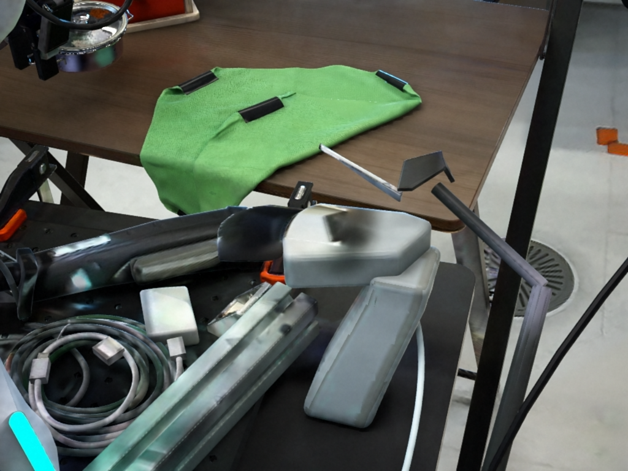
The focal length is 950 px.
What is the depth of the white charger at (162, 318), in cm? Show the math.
Physical size ≈ 3.8 cm
Edge pixels: (144, 321), (193, 313)
Size in the image = √((193 − 144)² + (321 − 313)²) = 50 px
Distance from the camera = focal length × physical size / size in the image = 950 × 3.8 / 50 = 72.2 cm
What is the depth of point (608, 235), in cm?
194.7
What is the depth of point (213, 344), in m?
0.69
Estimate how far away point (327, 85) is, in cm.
108.6
